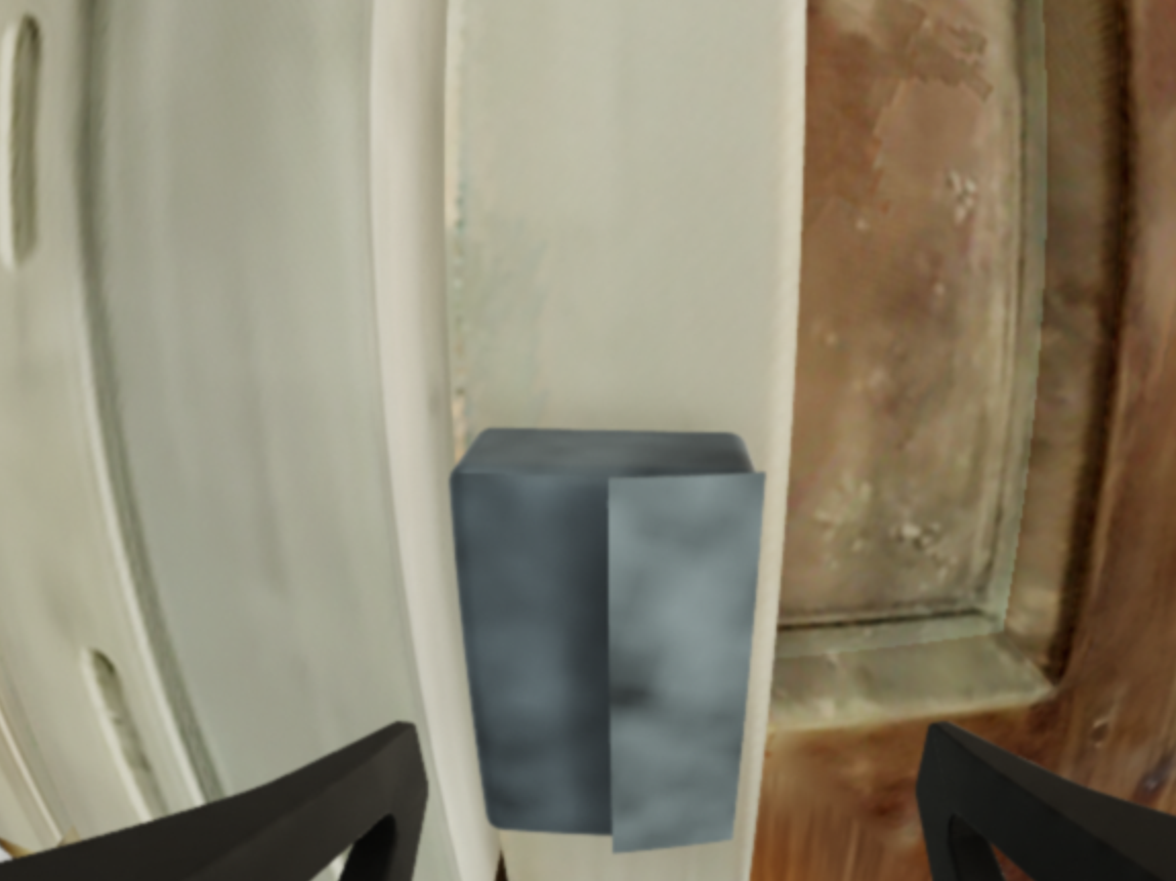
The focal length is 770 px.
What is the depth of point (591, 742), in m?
0.136
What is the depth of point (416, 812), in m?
0.100
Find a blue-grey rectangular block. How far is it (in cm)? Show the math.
Location: (554, 556)
Edge pixels: (463, 638), (751, 644)
Apparent size = √((751 - 463)² + (644 - 638)²) = 288 px
Actual size ≈ 5.1 cm
Depth = focal length × actual size / apparent size = 770 × 5.1 / 288 = 13.6 cm
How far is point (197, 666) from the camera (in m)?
0.160
